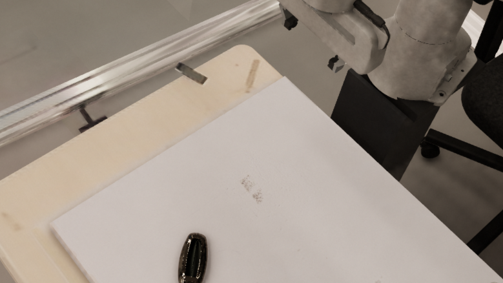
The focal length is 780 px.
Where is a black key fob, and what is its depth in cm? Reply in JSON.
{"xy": [188, 269], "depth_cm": 116.6}
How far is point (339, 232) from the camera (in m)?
1.233
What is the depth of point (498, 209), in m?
2.034
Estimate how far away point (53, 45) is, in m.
2.256
